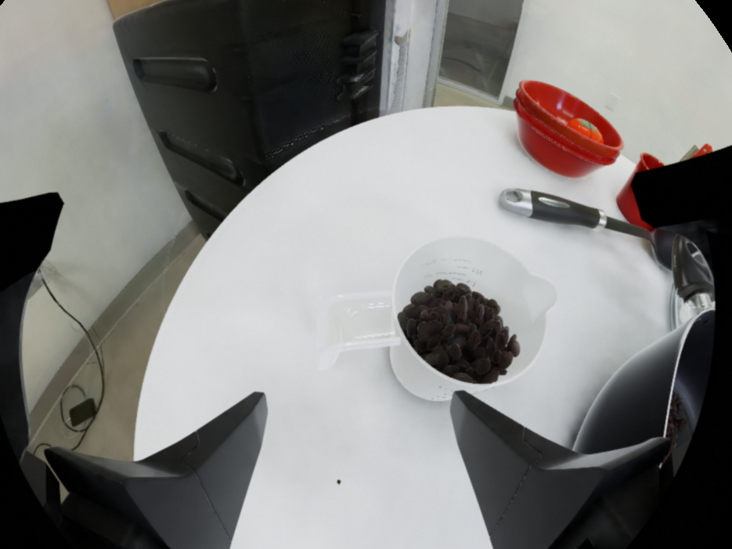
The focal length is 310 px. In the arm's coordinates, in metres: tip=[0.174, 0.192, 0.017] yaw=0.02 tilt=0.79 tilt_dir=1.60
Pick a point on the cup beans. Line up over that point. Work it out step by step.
Cup beans: at (499, 361)
Spot straight below the gripper: (356, 423)
Error right in the image ~ 0.076 m
Error up in the image ~ 0.023 m
Image right, in the arm's axes = (cos(yaw), sin(yaw)) = (cos(0.02), sin(0.02)) = (1.000, 0.020)
Image up, in the arm's axes = (-sin(yaw), cos(yaw)) = (-0.020, 1.000)
Move = error right * image right + error up * image up = 0.076 * (1.000, 0.020) + 0.023 * (-0.020, 1.000) = (0.076, 0.025) m
Goal = tip + move = (0.174, 0.192) + (0.076, 0.025) = (0.250, 0.217) m
Length of the move = sqrt(0.076**2 + 0.025**2) = 0.080 m
Lined up before moving (within 0.02 m)? 0.080 >= 0.02, so no
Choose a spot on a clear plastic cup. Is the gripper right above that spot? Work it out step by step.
Clear plastic cup: at (368, 313)
Spot straight below the gripper: (356, 423)
Error right in the image ~ 0.005 m
Error up in the image ~ 0.047 m
Image right, in the arm's axes = (cos(yaw), sin(yaw)) = (cos(0.02), sin(0.02)) = (1.000, 0.020)
Image up, in the arm's axes = (-sin(yaw), cos(yaw)) = (-0.020, 1.000)
Move = error right * image right + error up * image up = 0.005 * (1.000, 0.020) + 0.047 * (-0.020, 1.000) = (0.004, 0.047) m
Goal = tip + move = (0.174, 0.192) + (0.004, 0.047) = (0.178, 0.239) m
Length of the move = sqrt(0.004**2 + 0.047**2) = 0.047 m
Lined up (within 0.02 m)? 0.047 >= 0.02, so no
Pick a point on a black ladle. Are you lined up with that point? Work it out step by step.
Black ladle: at (597, 222)
Spot straight below the gripper: (356, 423)
Error right in the image ~ 0.260 m
Error up in the image ~ 0.168 m
Image right, in the arm's axes = (cos(yaw), sin(yaw)) = (cos(0.02), sin(0.02)) = (1.000, 0.020)
Image up, in the arm's axes = (-sin(yaw), cos(yaw)) = (-0.020, 1.000)
Move = error right * image right + error up * image up = 0.260 * (1.000, 0.020) + 0.168 * (-0.020, 1.000) = (0.257, 0.173) m
Goal = tip + move = (0.174, 0.192) + (0.257, 0.173) = (0.431, 0.365) m
Length of the move = sqrt(0.257**2 + 0.173**2) = 0.310 m
Lined up (within 0.02 m)? 0.310 >= 0.02, so no
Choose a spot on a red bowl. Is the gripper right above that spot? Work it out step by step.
Red bowl: at (531, 117)
Spot straight below the gripper: (356, 423)
Error right in the image ~ 0.211 m
Error up in the image ~ 0.299 m
Image right, in the arm's axes = (cos(yaw), sin(yaw)) = (cos(0.02), sin(0.02)) = (1.000, 0.020)
Image up, in the arm's axes = (-sin(yaw), cos(yaw)) = (-0.020, 1.000)
Move = error right * image right + error up * image up = 0.211 * (1.000, 0.020) + 0.299 * (-0.020, 1.000) = (0.205, 0.303) m
Goal = tip + move = (0.174, 0.192) + (0.205, 0.303) = (0.379, 0.495) m
Length of the move = sqrt(0.205**2 + 0.303**2) = 0.366 m
Lined up (within 0.02 m)? 0.366 >= 0.02, so no
